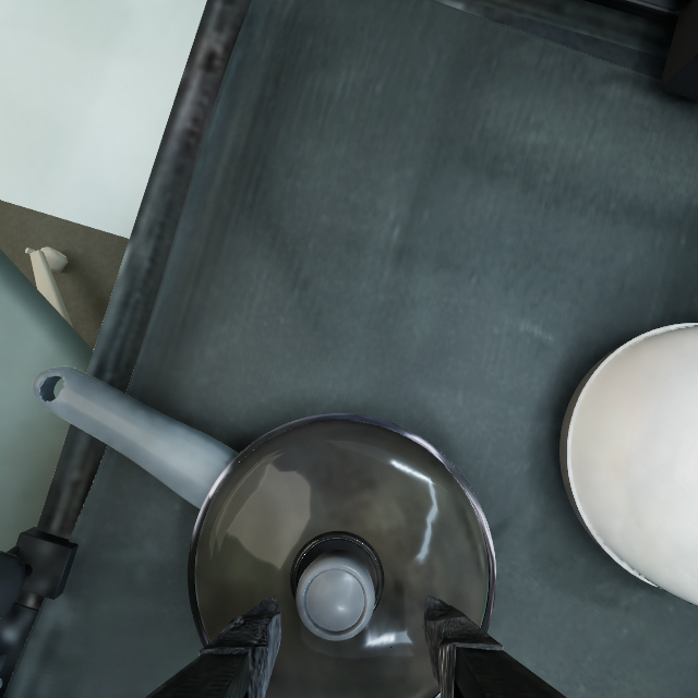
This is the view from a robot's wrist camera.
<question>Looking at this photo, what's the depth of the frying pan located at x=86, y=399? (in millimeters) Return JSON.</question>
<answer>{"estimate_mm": 163}</answer>
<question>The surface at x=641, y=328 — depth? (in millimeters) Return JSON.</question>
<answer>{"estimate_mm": 200}</answer>
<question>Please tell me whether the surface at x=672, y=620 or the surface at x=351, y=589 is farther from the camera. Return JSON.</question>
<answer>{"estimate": "surface at x=672, y=620"}</answer>
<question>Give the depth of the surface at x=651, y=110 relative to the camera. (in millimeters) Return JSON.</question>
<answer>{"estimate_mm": 208}</answer>
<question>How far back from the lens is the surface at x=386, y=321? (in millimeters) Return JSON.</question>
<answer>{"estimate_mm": 199}</answer>
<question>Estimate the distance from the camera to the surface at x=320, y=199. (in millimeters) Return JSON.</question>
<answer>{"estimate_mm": 202}</answer>
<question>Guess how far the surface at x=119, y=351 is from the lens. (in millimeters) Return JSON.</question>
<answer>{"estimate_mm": 197}</answer>
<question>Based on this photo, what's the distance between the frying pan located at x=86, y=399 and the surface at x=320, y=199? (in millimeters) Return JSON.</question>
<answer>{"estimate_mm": 140}</answer>
